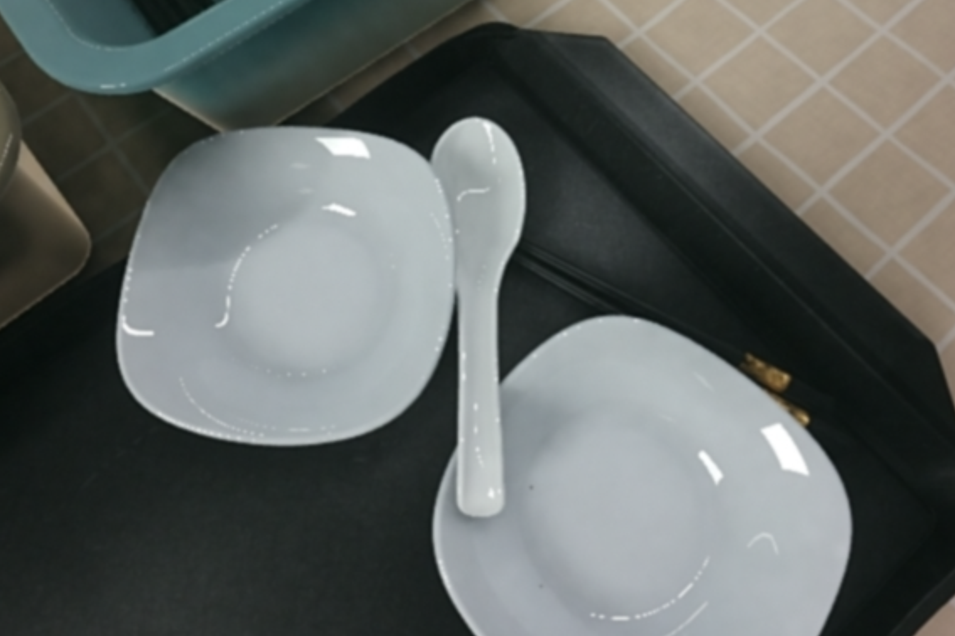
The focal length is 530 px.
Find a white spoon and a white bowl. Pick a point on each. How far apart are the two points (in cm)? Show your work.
White spoon: at (487, 217), depth ≈ 22.8 cm
White bowl: at (310, 315), depth ≈ 22.1 cm
Difference across the image ≈ 8.6 cm
Depth difference = 22.8 - 22.1 = 0.7 cm
Distance = √(difference across the image² + depth difference²) = √(8.6² + 0.7²) = 8.6 cm
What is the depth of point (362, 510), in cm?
20.4
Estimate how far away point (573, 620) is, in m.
0.184
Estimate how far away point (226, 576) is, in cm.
19.8
